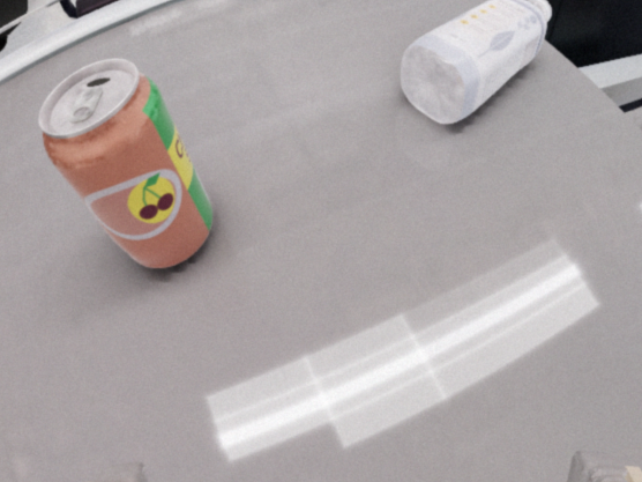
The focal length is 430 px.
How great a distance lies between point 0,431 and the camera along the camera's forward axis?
0.680 feet

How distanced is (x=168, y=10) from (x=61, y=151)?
0.37m

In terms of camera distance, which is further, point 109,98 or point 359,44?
point 359,44

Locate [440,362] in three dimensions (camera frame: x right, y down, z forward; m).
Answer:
(0.065, 0.066, 0.220)

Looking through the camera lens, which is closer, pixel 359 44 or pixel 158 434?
pixel 158 434

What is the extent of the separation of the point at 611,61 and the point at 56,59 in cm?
127.4

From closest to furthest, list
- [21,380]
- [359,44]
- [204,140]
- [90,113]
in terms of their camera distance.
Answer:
1. [90,113]
2. [21,380]
3. [204,140]
4. [359,44]

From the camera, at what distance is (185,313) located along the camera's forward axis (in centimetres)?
24.5

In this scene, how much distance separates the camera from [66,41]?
1.395ft

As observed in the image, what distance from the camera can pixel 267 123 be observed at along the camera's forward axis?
32.0 centimetres

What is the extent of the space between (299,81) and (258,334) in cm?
21.8

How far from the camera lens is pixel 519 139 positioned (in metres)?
0.30

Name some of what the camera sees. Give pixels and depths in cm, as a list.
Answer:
- soda can (136, 192): 19.4 cm
- plastic bottle (447, 62): 26.1 cm

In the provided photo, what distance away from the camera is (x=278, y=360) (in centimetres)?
22.7

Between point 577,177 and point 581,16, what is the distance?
2.552ft

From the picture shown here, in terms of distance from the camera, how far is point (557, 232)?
255 mm

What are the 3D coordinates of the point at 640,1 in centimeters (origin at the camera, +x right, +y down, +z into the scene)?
(82.3, -62.7, 76.0)

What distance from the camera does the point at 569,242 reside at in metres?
0.25
